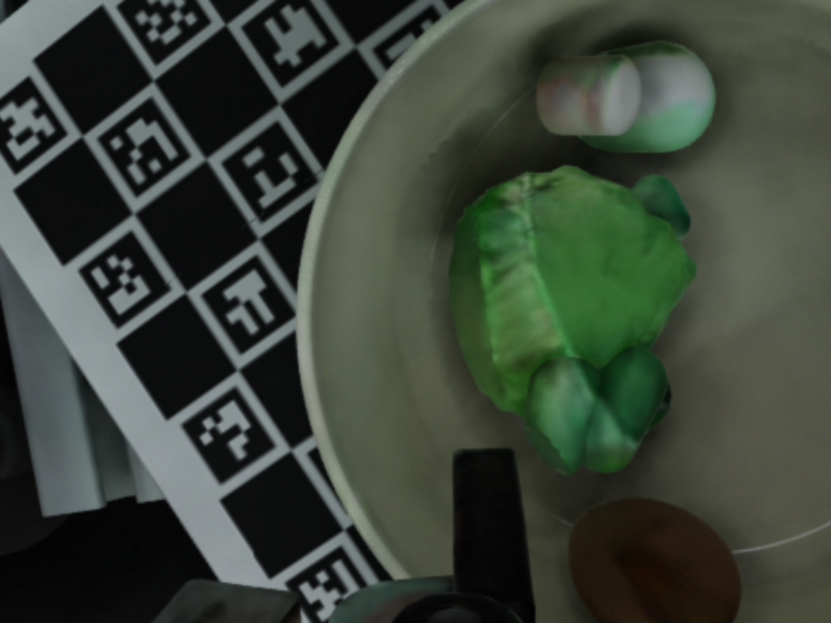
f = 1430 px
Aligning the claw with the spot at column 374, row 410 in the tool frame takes 4.5 centimeters left and 2.1 centimeters down.
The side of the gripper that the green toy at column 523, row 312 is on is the left.
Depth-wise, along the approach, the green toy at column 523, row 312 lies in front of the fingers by 8.5 centimeters.
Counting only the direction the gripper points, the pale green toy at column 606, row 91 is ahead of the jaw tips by 9.0 centimeters.
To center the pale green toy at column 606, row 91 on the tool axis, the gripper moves 0.4 centimeters left and 3.7 centimeters up.
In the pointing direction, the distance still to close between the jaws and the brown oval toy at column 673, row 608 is 6.5 centimeters.
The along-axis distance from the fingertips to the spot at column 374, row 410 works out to 8.7 centimeters.
